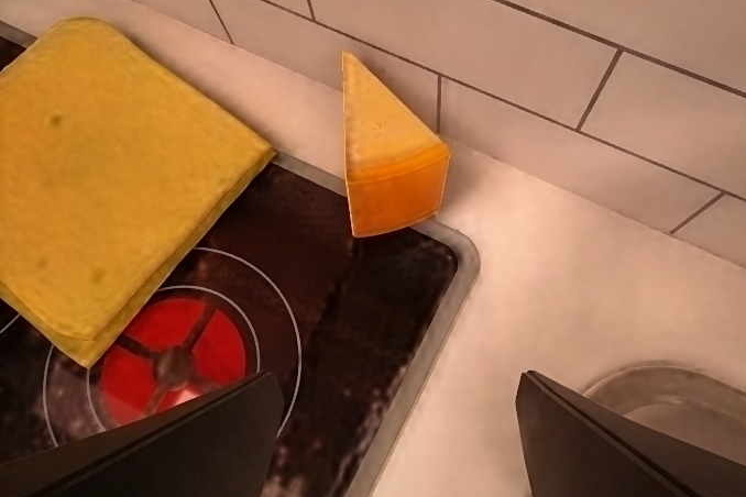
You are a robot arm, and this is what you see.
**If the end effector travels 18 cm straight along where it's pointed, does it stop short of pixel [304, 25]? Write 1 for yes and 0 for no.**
0

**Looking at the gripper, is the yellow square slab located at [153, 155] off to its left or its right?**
From what I can see, left.

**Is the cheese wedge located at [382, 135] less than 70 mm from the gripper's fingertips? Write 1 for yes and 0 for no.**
0

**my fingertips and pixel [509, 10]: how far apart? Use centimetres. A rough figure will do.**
Close to 10 cm.

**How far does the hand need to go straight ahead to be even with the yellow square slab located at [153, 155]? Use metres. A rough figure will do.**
Roughly 0.11 m.

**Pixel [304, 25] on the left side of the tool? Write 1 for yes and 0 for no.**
1

